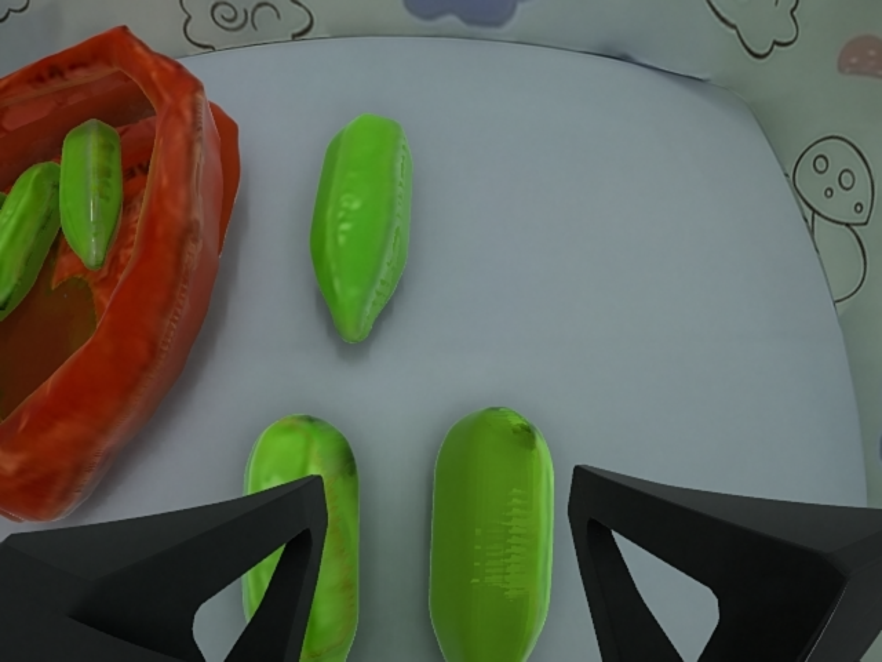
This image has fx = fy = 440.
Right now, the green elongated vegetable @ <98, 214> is 24.1 centimetres from the gripper tips.
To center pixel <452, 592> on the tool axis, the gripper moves 0.3 centimetres right and 5.9 centimetres down.
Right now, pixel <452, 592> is 6.4 centimetres from the gripper tips.
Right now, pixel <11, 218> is 30.3 centimetres from the gripper tips.
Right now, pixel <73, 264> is 27.9 centimetres from the gripper tips.
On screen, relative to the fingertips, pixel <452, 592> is lower.
